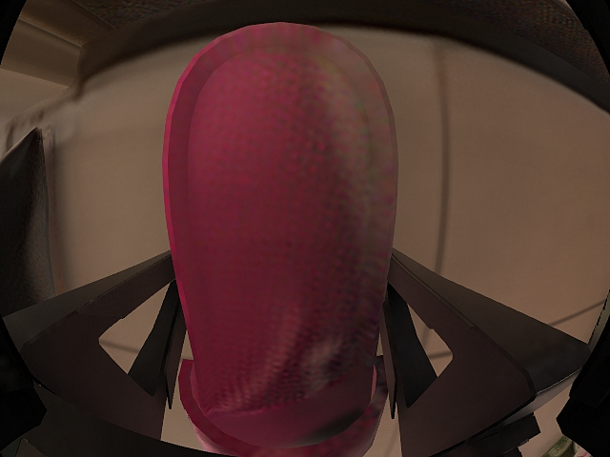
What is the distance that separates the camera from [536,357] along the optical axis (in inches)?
1.05

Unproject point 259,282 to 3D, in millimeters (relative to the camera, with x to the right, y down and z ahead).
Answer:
(-16, 19, 89)

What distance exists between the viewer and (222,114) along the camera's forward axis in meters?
0.07

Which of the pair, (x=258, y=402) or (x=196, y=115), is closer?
(x=196, y=115)

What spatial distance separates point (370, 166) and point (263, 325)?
69 millimetres

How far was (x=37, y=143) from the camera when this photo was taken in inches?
3.52

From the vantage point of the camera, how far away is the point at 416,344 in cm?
7.8

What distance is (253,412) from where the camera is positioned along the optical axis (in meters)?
0.10

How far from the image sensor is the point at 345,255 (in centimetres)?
8.9

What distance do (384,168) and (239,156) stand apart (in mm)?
46

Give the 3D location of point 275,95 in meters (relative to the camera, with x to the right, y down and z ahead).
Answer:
(-0.009, -0.042, 0.075)

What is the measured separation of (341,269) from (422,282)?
0.03m

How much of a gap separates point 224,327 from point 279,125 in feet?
0.25

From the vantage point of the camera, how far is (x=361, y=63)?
6.9 cm

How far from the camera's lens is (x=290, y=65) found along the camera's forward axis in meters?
0.07

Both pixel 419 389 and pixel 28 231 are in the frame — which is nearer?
pixel 419 389

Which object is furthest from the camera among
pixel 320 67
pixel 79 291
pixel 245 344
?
pixel 245 344
